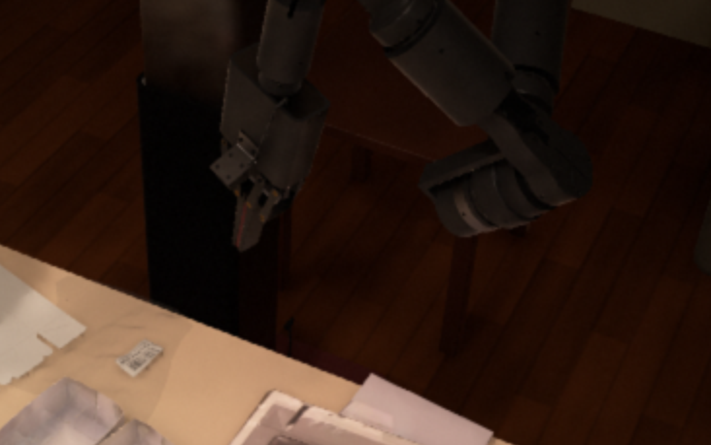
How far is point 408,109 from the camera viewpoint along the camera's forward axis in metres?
2.379

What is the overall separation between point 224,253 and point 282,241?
0.596 m

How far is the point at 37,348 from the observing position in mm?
1516

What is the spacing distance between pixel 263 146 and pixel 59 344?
433mm

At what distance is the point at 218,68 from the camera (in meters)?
1.780

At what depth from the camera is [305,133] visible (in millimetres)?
1195

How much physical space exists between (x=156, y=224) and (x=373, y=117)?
1.678 feet

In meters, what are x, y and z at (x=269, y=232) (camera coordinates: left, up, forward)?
(0.132, -0.015, 2.077)

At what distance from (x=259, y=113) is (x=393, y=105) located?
3.908 ft

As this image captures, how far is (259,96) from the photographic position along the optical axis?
119.6 cm

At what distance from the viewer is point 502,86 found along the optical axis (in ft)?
3.845

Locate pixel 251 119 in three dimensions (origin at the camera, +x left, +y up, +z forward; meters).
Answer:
(0.093, 0.092, 1.223)

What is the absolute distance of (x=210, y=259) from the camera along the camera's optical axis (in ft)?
6.564

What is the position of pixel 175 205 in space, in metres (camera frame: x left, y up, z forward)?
(0.258, 0.025, 1.962)

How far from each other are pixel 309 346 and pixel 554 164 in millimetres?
1350

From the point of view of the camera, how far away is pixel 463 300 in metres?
2.458

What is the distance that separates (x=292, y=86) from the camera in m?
1.185
